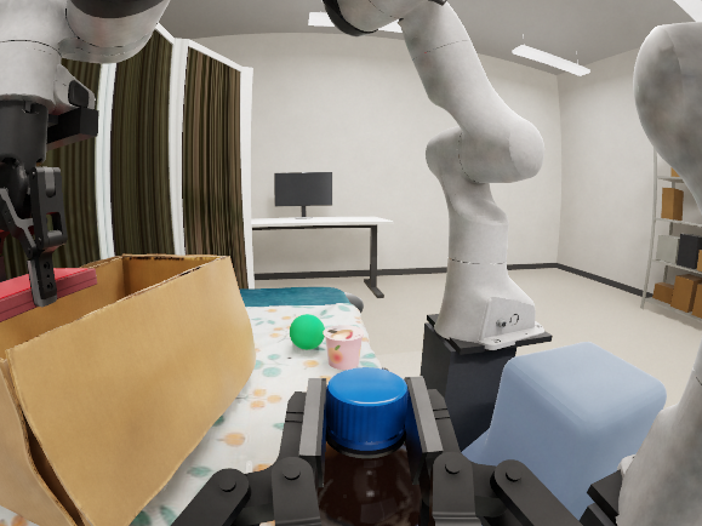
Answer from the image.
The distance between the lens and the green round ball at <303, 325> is 0.536 m.
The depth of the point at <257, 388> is 0.433 m.
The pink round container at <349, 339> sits 0.479 m from the camera.
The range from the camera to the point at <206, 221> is 1.561 m.
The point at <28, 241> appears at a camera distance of 0.171 m.
